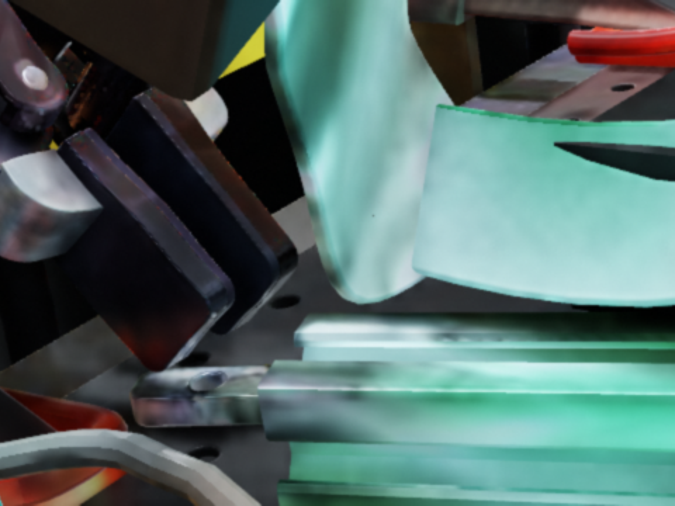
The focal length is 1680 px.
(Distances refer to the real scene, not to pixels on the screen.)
dist the spot at pixel column 82, row 336 to the spot at pixel column 398, row 368?
Answer:
The distance is about 13.7 centimetres.
So which is further, the spot at pixel column 248, row 375 or the spot at pixel column 82, row 336?
Answer:
Farther: the spot at pixel column 82, row 336
What distance separates the spot at pixel column 480, row 367 from the camera?
Answer:
Roughly 22.1 centimetres.
For this image, determine the depth of the spot at pixel column 599, row 409.
Answer:
About 21.1 centimetres from the camera.
Estimate the distance that separates the spot at pixel column 480, row 367 and the spot at pixel column 21, row 288.
Answer:
99.6 centimetres or so.
